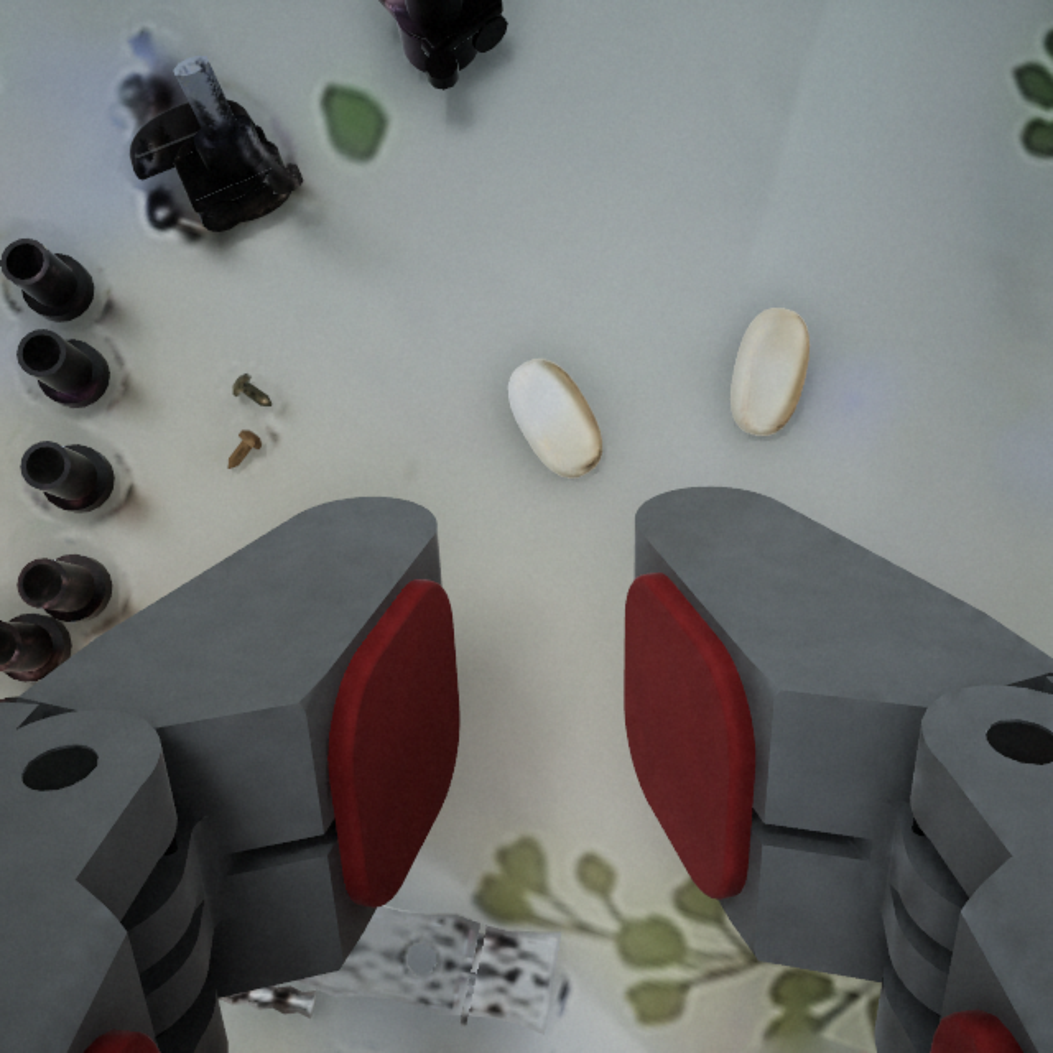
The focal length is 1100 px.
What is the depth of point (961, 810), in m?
0.085
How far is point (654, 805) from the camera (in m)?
0.131
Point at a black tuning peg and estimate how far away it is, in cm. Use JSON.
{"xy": [239, 186], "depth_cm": 18.1}
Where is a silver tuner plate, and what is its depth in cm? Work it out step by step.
Position in the image: (522, 997)
Edges: (418, 1006), (435, 913)
Size in the image = √((435 − 418)² + (1006 − 913)²) = 95 px
Physical size ≈ 1.5 cm
Depth = focal length × physical size / size in the image = 1100 × 1.5 / 95 = 17.4 cm
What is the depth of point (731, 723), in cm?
10.5
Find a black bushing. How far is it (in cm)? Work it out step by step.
Position in the image: (89, 375)
Edges: (31, 332), (98, 399)
Size in the image = √((98 − 31)² + (399 − 332)²) = 95 px
Physical size ≈ 1.6 cm
Depth = focal length × physical size / size in the image = 1100 × 1.6 / 95 = 18.5 cm
